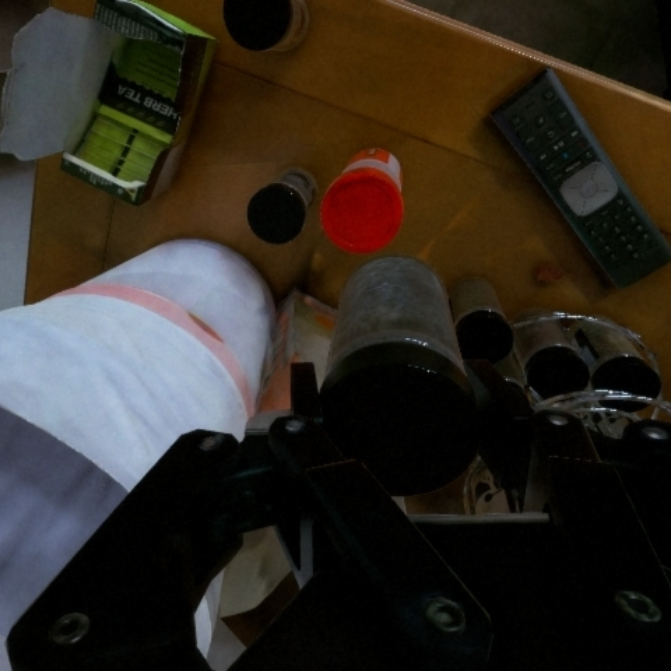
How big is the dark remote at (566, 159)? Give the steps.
Physical size: about 18.8 cm
Edges: (517, 86), (644, 276)
Size in pixels = sqrt((644 - 517)^2 + (276 - 86)^2) = 229 px
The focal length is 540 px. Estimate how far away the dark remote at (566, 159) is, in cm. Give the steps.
Depth = focal length * physical size / size in pixels = 540 * 18.8 / 229 = 44.3 cm
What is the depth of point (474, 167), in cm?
45.4
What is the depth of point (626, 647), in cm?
6.5
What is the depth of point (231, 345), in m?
0.39
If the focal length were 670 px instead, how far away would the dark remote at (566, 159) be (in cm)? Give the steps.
Depth = focal length * physical size / size in pixels = 670 * 18.8 / 229 = 55.0 cm
